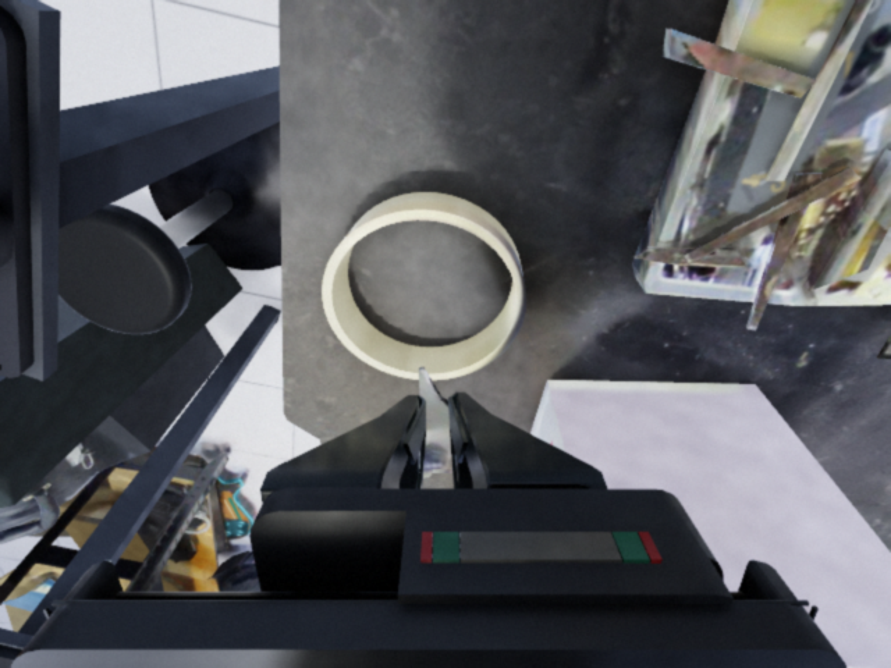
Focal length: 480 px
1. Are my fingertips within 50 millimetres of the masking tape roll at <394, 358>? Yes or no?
No.
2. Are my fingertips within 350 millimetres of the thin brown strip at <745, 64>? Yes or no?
Yes.
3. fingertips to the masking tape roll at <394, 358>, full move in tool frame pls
25 millimetres to the left, then 26 millimetres down, then 95 millimetres forward.
